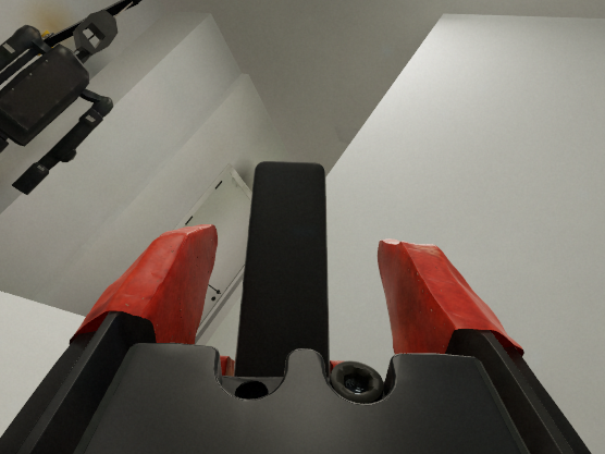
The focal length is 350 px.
[request] quick q: the spot at pixel (397, 111) farther from cam than the spot at pixel (344, 234)?
[A] No
[B] Yes
[reply] [B] Yes
[request] Compute the depth of the spot at pixel (315, 209) in camera coordinates.
[A] 0.12 meters
[B] 0.20 meters
[C] 0.07 meters
[D] 0.32 meters
[reply] [A] 0.12 meters
[request] Where along the depth axis is the spot at pixel (585, 118), counting from the camera?
[A] 0.88 meters
[B] 3.42 meters
[C] 1.38 meters
[D] 2.17 meters
[reply] [C] 1.38 meters
[request] distance camera the spot at pixel (456, 274)
[A] 0.28 meters
[B] 0.15 meters
[C] 0.08 meters
[reply] [C] 0.08 meters
